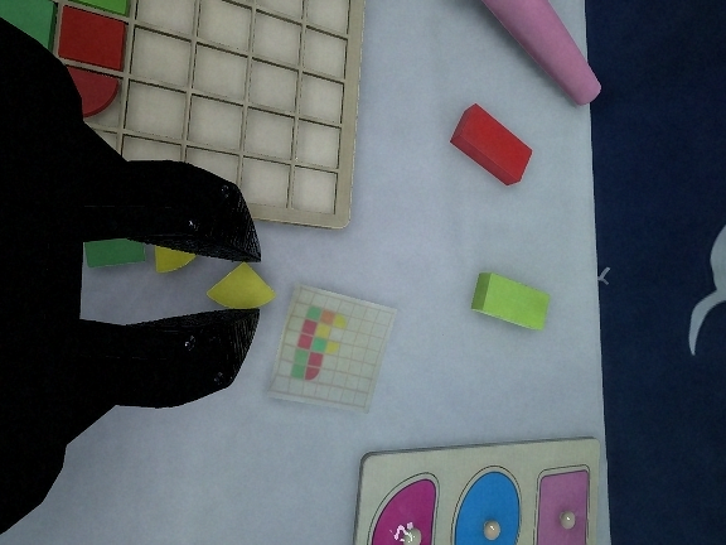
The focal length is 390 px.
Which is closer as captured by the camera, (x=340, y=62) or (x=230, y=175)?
(x=230, y=175)

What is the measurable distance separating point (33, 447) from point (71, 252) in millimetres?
33

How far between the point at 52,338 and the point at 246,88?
0.194 metres

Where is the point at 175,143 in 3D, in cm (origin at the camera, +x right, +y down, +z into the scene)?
(-9.9, -6.9, 21.2)

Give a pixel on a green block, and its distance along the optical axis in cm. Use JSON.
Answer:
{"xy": [519, 304], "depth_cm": 27.7}

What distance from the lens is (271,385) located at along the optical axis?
8.99 inches

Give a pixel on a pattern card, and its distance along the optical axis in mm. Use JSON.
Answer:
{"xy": [328, 352], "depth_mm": 243}

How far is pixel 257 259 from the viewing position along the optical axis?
0.191 meters

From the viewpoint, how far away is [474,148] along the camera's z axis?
0.270 metres

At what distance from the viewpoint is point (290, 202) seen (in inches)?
9.10

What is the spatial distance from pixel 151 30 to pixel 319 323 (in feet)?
0.600

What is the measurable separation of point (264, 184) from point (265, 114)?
0.042 m

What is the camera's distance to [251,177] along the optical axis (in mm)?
227

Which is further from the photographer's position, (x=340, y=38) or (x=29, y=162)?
(x=340, y=38)

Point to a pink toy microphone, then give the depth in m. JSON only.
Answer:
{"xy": [522, 19], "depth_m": 0.270}

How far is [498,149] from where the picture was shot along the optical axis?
0.275m

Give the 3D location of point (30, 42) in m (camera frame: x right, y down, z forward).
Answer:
(-0.054, -0.037, 0.066)

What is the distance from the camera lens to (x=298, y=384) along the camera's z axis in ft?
0.770

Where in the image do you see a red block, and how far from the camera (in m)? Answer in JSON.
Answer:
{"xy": [495, 145], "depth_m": 0.274}

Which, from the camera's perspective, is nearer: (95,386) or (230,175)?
(95,386)

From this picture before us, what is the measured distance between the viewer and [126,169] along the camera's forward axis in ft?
0.351
